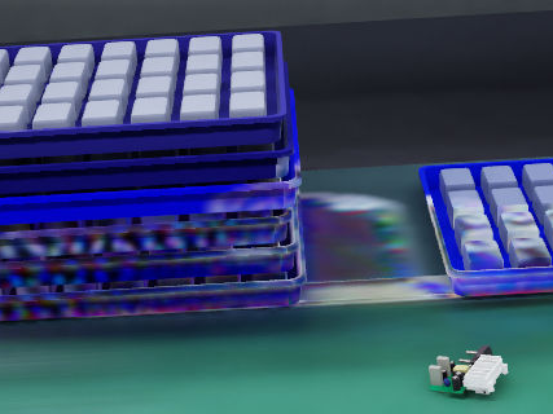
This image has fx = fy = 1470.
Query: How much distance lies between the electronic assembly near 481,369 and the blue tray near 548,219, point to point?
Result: 0.35 m.
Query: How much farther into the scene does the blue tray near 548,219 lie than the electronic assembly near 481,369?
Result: 0.29 m.
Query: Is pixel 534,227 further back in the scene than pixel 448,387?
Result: Yes.
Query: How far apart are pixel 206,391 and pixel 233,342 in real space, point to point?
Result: 0.10 m.
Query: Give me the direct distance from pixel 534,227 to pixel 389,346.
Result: 0.27 m.
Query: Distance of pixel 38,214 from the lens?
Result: 1.62 m.
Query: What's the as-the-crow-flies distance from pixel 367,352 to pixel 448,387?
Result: 0.12 m.
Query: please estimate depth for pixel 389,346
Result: 1.58 m.
